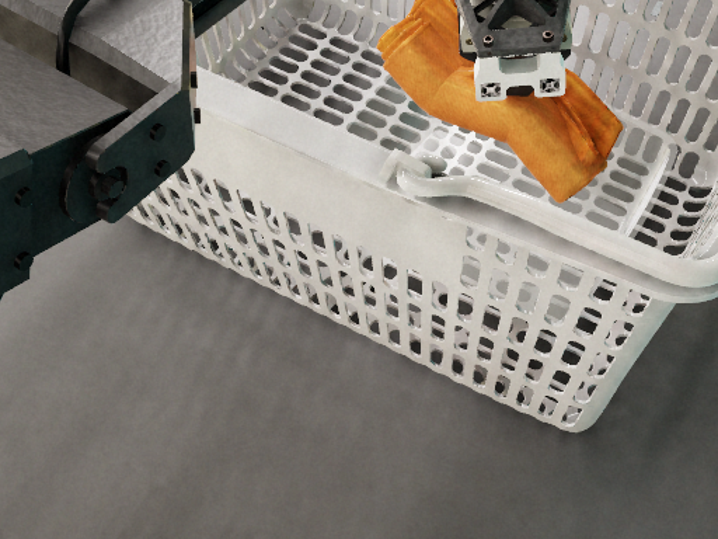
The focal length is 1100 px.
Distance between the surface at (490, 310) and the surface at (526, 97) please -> about 158 mm
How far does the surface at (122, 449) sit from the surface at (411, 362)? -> about 190 mm
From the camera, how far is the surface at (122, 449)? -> about 693 mm
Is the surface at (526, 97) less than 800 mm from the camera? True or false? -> true
